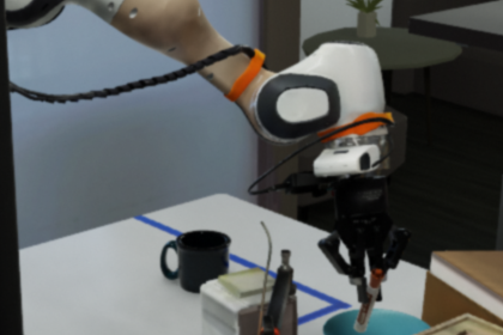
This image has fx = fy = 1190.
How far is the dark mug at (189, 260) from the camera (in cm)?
232.8
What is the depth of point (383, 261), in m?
1.68
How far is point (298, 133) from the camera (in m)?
1.60
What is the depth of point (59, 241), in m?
2.48
